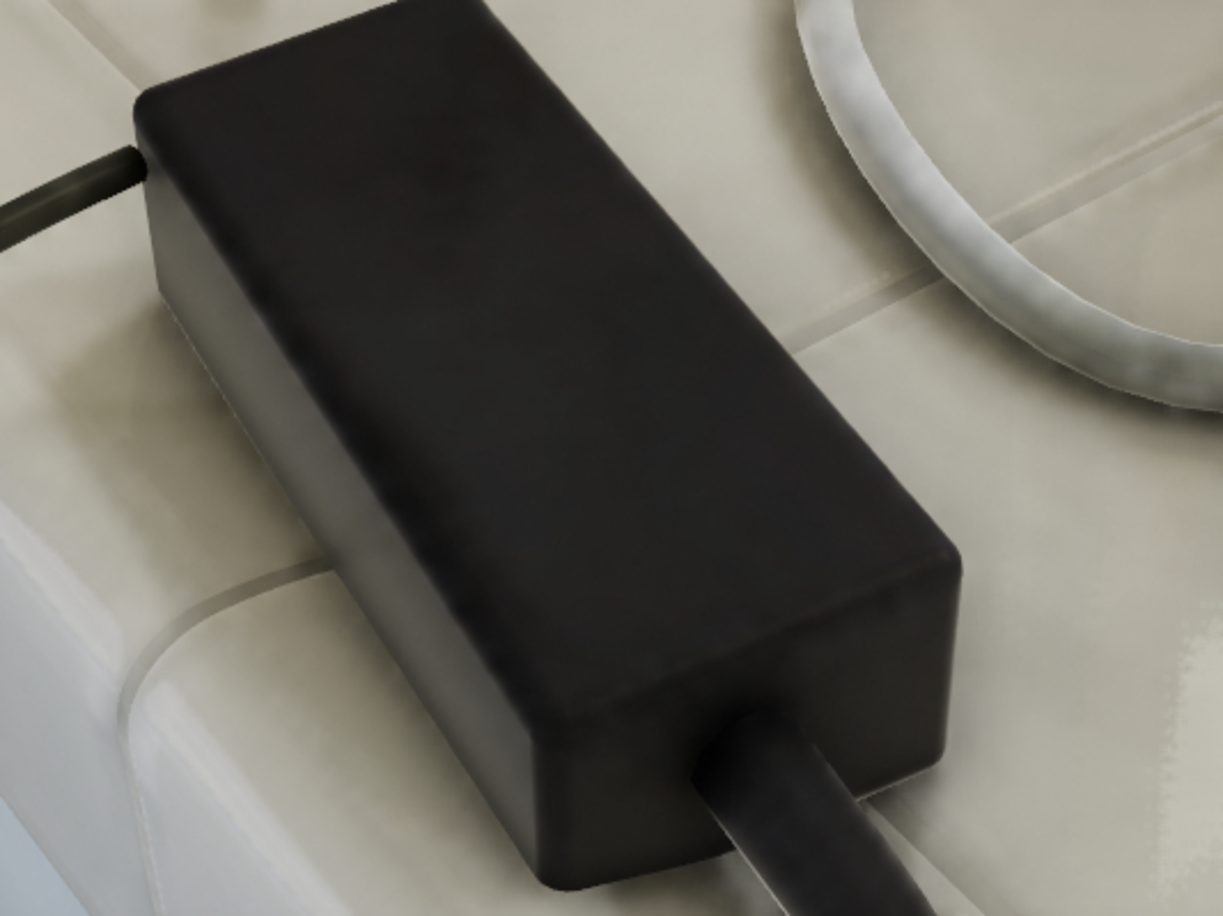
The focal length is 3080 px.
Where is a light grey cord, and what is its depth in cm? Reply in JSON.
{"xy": [1189, 370], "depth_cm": 34.1}
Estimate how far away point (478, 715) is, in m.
0.30
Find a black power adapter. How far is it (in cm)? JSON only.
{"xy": [609, 595], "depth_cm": 29.0}
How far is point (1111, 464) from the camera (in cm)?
34.0
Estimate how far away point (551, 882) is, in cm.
29.5
